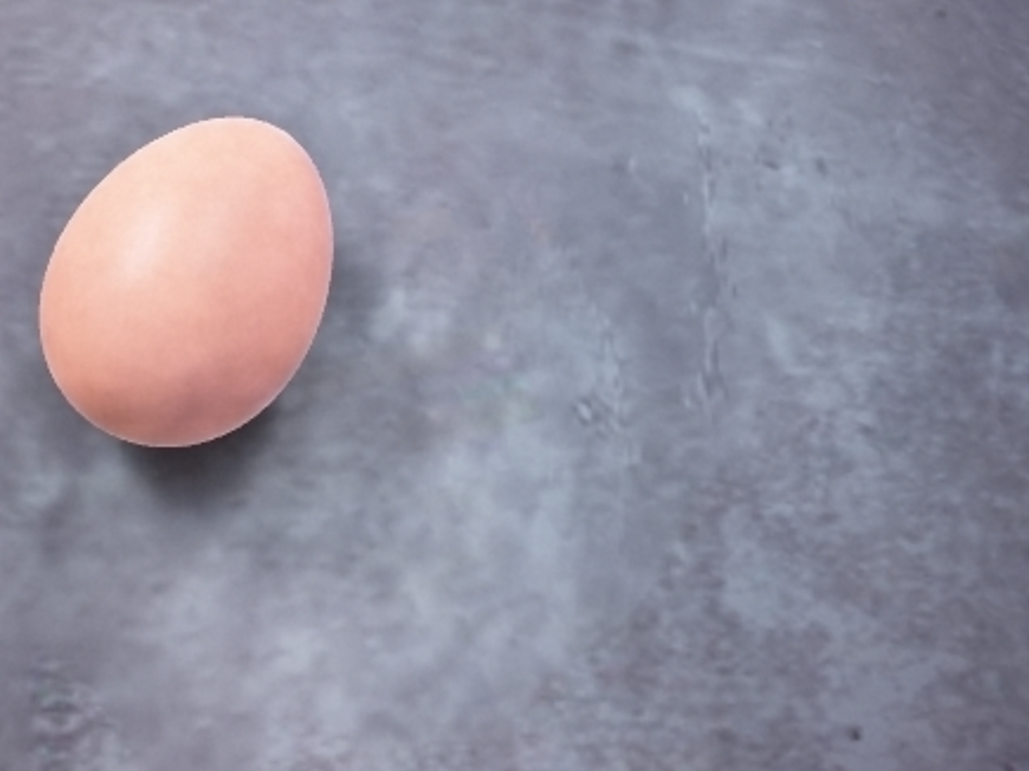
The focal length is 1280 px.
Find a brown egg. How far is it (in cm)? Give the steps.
Position in the image: (221, 221)
Opposite edges: (96, 425), (290, 134)
Size in the image = √((290 − 96)² + (425 − 134)²) = 350 px
True size ≈ 5.4 cm
Depth = focal length × true size ÷ size in the image = 1280 × 5.4 ÷ 350 = 19.7 cm
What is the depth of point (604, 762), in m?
0.213
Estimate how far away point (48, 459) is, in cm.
21.0
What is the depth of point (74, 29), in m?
0.241
